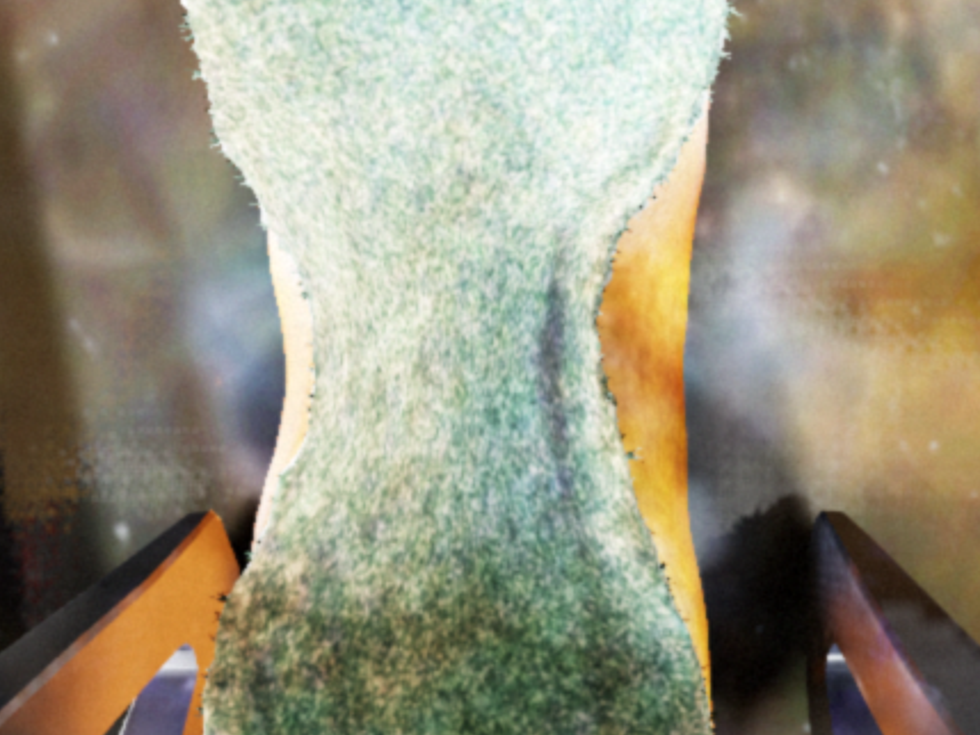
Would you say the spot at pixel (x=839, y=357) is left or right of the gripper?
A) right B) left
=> A)
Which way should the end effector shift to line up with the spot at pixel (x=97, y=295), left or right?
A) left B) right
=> A)
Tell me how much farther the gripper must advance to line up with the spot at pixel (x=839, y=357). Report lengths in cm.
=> 1.8 centimeters
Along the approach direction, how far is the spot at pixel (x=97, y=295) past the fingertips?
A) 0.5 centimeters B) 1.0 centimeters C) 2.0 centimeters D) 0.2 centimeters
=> C)
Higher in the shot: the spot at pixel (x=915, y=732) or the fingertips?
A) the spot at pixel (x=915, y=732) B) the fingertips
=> B)
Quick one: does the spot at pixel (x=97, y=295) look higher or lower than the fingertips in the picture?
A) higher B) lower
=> A)
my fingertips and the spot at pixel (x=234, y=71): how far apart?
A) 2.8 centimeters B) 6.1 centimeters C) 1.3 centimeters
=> B)
